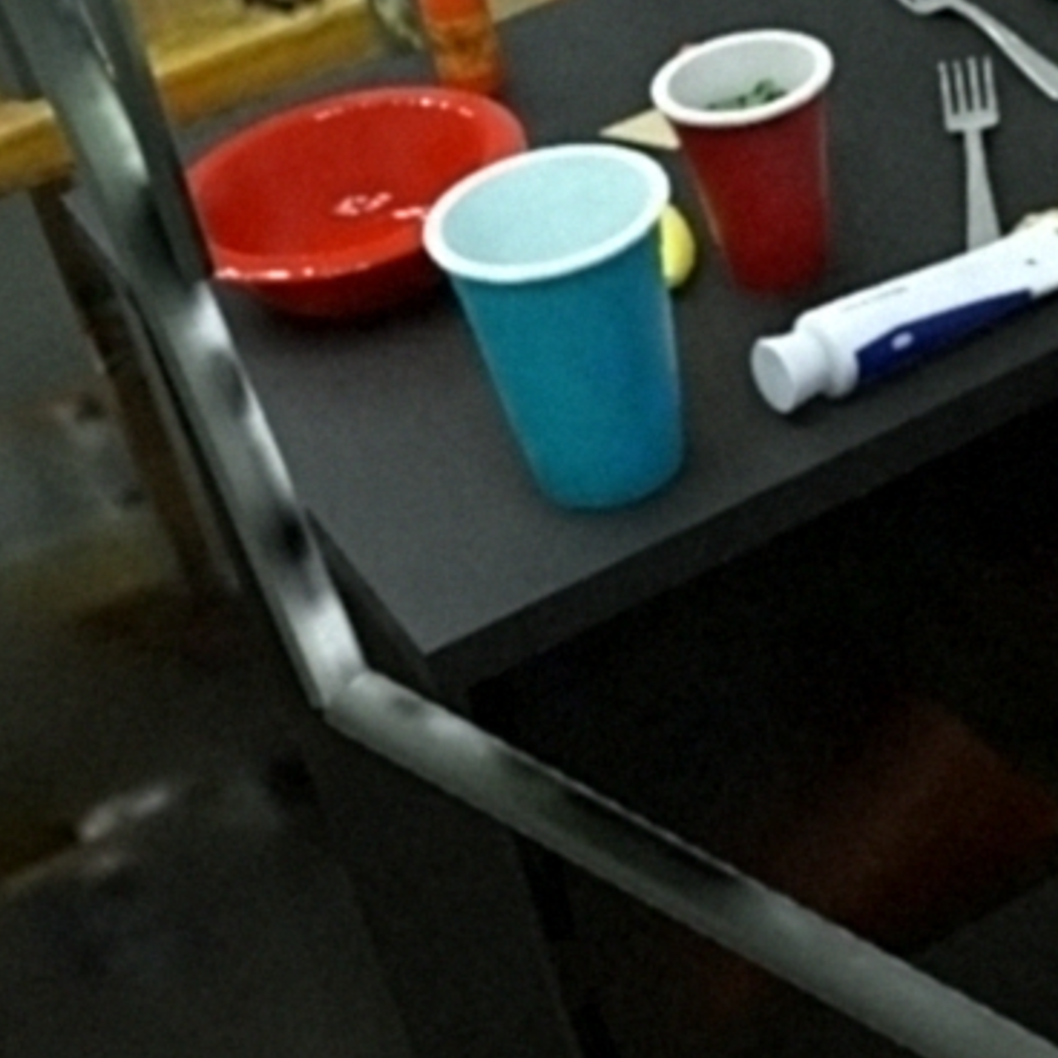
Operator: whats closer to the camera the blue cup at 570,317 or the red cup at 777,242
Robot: The closer one is the blue cup.
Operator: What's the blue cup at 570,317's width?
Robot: It measures about 3.0 inches.
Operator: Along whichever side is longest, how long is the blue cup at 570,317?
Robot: Roughly 5.6 inches at its longest.
